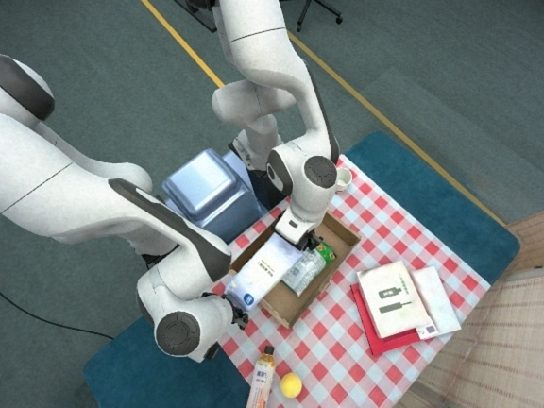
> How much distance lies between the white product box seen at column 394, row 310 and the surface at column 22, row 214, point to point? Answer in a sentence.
My estimate is 0.919 metres.
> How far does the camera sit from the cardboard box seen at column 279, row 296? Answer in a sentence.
That's 0.962 metres.
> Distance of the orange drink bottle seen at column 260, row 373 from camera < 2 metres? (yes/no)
Yes
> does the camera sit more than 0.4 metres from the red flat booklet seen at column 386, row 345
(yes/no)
Yes
